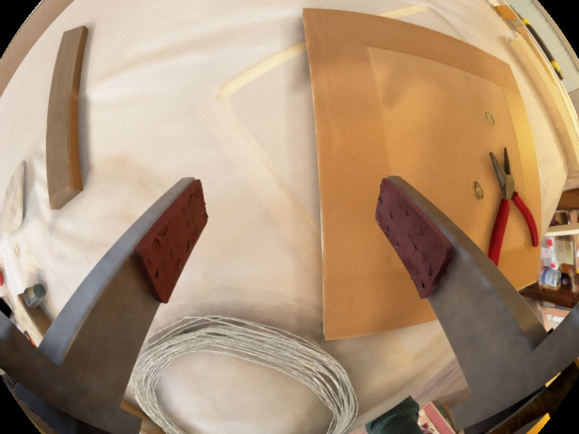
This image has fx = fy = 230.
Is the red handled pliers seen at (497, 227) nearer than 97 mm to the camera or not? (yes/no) No
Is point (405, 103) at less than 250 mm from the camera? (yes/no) Yes
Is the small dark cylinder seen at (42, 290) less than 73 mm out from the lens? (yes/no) No
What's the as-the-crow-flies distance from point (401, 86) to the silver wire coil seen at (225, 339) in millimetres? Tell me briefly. ~228 mm
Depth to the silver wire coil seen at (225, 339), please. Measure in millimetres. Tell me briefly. Around 139 mm.
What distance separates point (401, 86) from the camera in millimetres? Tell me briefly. Approximately 140 mm.
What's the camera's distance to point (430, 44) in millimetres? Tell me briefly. It's roughly 139 mm from the lens.
